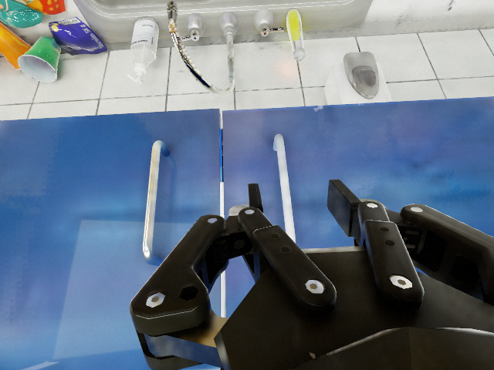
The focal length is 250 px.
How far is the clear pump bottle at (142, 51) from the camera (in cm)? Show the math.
Real size ~ 6.7 cm
Endpoints: (130, 50), (155, 53)
Apparent size = sqrt((155 - 130)**2 + (53 - 50)**2) = 25 px
Depth = focal length * real size / apparent size = 250 * 6.7 / 25 = 67.0 cm
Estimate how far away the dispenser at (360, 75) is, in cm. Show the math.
Real size ~ 7.8 cm
Endpoints: (346, 77), (378, 73)
Apparent size = sqrt((378 - 346)**2 + (77 - 73)**2) = 32 px
Depth = focal length * real size / apparent size = 250 * 7.8 / 32 = 60.9 cm
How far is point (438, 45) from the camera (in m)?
0.792
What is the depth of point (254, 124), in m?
0.255
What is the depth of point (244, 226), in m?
0.116
